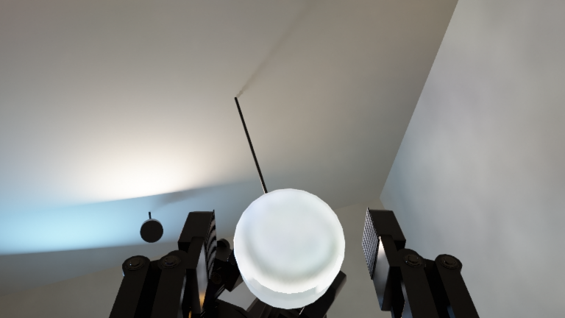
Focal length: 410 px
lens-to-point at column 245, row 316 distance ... 20 centimeters
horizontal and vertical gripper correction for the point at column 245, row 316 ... Left by 2 centimeters, then down by 7 centimeters
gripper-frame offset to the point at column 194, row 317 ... Left by 4 centimeters, then down by 6 centimeters, then forward by 1 centimeter
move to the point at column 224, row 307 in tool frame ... Left by 3 centimeters, then down by 7 centimeters, then forward by 2 centimeters
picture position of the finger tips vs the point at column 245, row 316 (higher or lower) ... Higher
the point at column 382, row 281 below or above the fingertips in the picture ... Below
